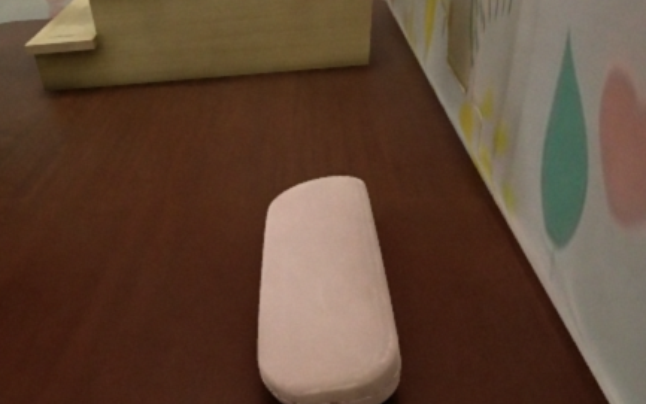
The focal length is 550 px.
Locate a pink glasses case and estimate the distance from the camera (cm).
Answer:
[334,278], 24.0 cm

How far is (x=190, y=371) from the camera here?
0.242m

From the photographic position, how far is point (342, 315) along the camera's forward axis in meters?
0.223

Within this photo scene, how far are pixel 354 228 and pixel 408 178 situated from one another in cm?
13.4

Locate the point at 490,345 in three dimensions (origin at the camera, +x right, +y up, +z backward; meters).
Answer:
(0.074, -0.066, -0.263)

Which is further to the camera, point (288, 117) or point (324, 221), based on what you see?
point (288, 117)

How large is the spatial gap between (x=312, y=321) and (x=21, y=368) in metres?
0.142

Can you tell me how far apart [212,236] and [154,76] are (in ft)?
0.977

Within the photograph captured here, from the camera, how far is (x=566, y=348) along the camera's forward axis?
0.263m

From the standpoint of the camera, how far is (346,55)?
58.7 cm

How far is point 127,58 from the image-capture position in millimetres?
553

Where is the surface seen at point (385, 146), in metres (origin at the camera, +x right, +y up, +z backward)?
(0.045, 0.040, -0.436)

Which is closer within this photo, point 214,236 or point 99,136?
point 214,236

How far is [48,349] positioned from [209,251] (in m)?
0.107

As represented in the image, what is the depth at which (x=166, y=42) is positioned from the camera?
551mm

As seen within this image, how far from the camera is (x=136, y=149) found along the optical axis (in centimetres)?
43.7

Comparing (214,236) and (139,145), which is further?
(139,145)

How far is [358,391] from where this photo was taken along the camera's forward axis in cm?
20.5
